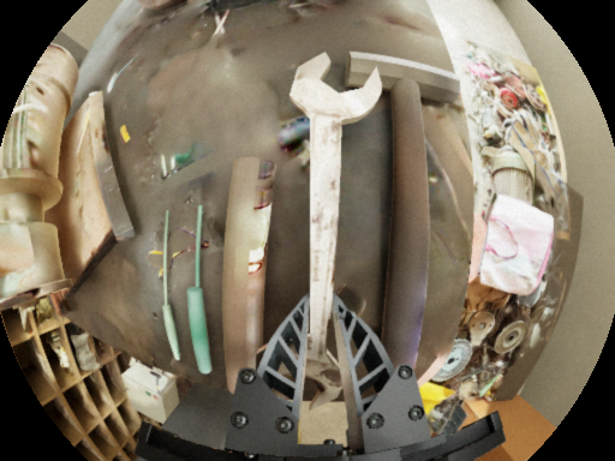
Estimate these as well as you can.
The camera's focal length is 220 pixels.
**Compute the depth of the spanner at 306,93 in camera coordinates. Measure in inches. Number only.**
5

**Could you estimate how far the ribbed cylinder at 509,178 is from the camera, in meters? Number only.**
0.72

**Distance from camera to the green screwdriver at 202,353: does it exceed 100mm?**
yes

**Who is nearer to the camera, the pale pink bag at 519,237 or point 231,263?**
point 231,263

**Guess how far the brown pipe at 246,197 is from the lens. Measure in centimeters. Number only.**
14

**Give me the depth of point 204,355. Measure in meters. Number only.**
0.17

